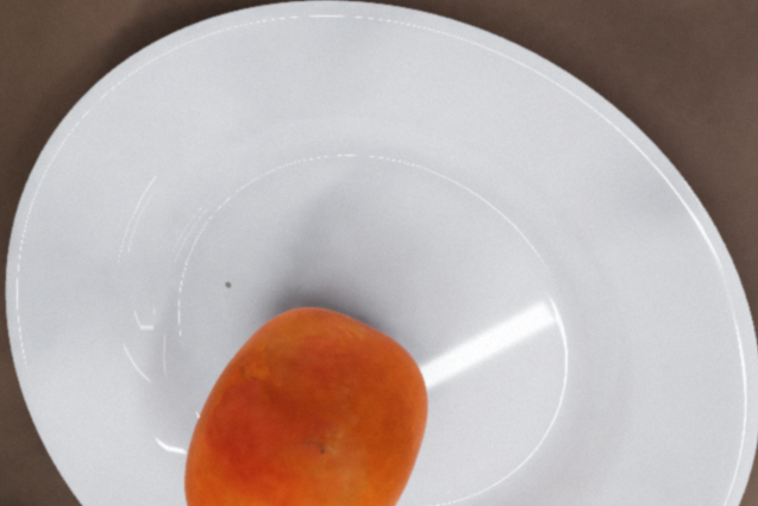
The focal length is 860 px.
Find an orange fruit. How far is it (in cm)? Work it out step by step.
Pixel: (258, 445)
Edges: (208, 395), (402, 492)
Apparent span = √((402 − 208)² + (492 − 395)²) = 217 px
Physical span ≈ 5.7 cm
Distance from the camera = focal length × physical span ÷ apparent span = 860 × 5.7 ÷ 217 = 22.6 cm
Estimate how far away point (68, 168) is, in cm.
25.2
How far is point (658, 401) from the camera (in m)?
0.238
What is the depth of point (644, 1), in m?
0.224
